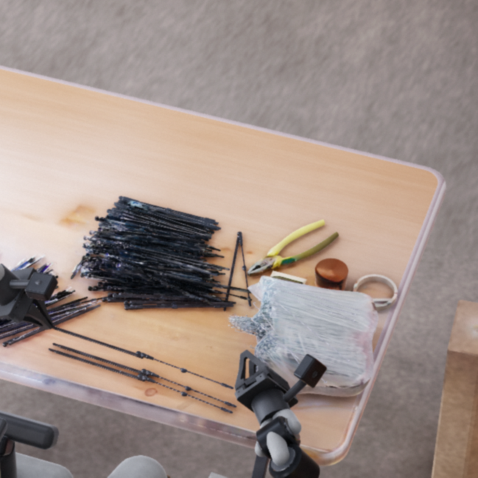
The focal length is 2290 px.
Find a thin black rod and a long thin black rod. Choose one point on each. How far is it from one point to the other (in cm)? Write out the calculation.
Thin black rod: at (142, 250), depth ≈ 410.0 cm
Long thin black rod: at (139, 353), depth ≈ 390.2 cm
Difference in the image plane ≈ 17.1 cm
Depth difference = 410.0 − 390.2 = 19.8 cm
Distance = √(difference in the image plane² + depth difference²) = √(17.1² + 19.8²) = 26.2 cm
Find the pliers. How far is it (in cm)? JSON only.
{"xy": [270, 258], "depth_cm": 412.9}
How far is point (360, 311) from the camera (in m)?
3.96
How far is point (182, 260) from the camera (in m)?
4.09
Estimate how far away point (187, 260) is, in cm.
409.3
